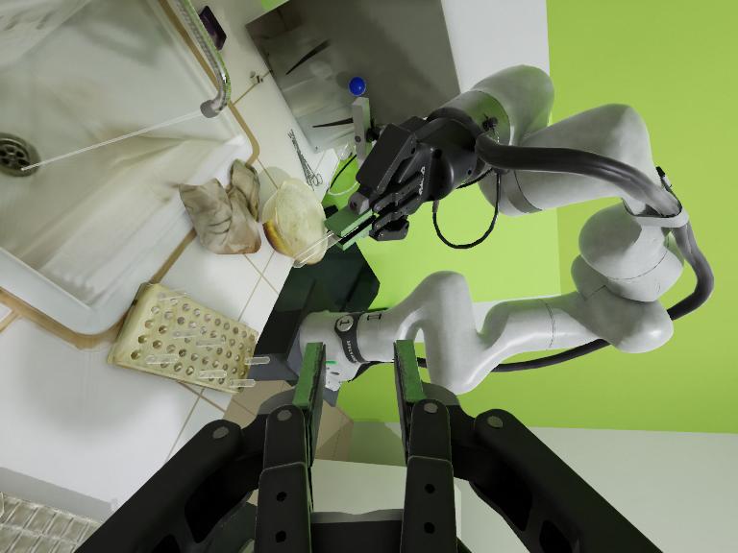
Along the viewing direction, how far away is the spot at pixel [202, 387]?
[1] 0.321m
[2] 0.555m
2
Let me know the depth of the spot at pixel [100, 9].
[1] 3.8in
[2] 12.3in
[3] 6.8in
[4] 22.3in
4
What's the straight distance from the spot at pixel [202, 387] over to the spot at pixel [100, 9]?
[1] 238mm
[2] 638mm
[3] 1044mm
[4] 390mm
2
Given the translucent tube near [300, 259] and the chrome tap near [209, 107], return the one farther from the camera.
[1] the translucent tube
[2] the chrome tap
2
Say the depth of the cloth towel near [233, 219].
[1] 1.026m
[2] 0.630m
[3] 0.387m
2
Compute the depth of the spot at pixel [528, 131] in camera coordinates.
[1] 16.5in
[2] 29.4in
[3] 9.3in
1
